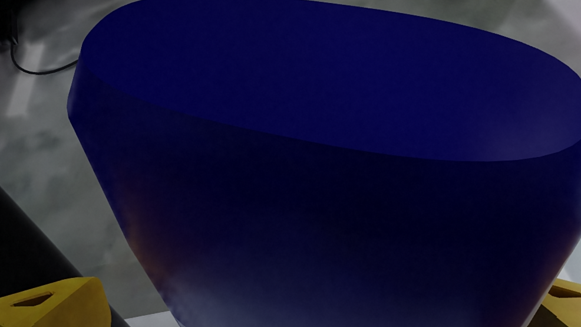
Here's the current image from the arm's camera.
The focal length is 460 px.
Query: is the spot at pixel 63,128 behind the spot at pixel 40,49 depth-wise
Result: no
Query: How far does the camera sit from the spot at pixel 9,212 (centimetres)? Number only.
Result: 9.8
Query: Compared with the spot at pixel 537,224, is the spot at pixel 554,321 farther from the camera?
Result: yes
